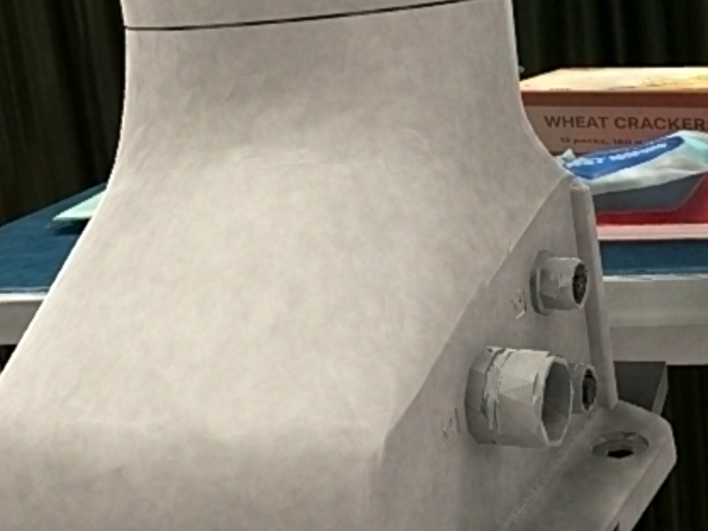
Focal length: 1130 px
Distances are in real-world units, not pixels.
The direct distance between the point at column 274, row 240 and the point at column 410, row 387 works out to 4.7 centimeters.
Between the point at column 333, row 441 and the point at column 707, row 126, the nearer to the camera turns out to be the point at column 333, row 441.
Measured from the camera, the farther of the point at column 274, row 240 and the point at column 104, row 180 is the point at column 104, row 180.
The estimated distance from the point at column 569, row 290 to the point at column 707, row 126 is 36.9 centimeters.
